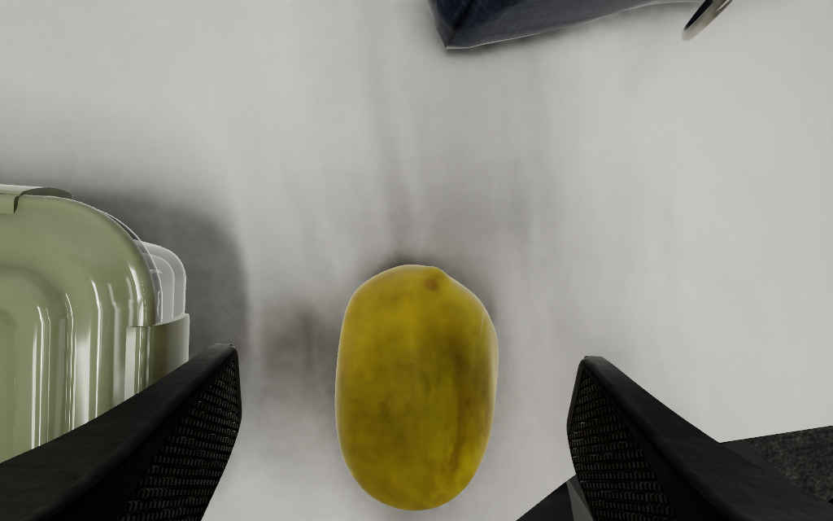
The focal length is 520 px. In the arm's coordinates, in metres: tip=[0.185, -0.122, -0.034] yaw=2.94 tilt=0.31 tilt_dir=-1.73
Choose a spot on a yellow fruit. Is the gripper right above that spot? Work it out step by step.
Yellow fruit: pixel (427, 330)
Where the gripper would land: (408, 377)
Gap right in the picture ≈ 0.004 m
Gap up in the picture ≈ 0.012 m
Picture right, in the arm's axes = (cos(yaw), sin(yaw)) = (cos(2.94), sin(2.94)) = (-0.980, 0.200)
Picture up, in the arm's axes = (-sin(yaw), cos(yaw)) = (-0.200, -0.980)
Move = gap right × picture right + gap up × picture up = 0.004 × (-0.980, 0.200) + 0.012 × (-0.200, -0.980) = (-0.006, -0.011) m
Goal = tip + move = (0.185, -0.122) + (-0.006, -0.011) = (0.179, -0.133) m
Length of the move = √((-0.006)² + (-0.011)²) = 0.013 m
Lined up (within 0.02 m)? 0.013 < 0.02, so yes
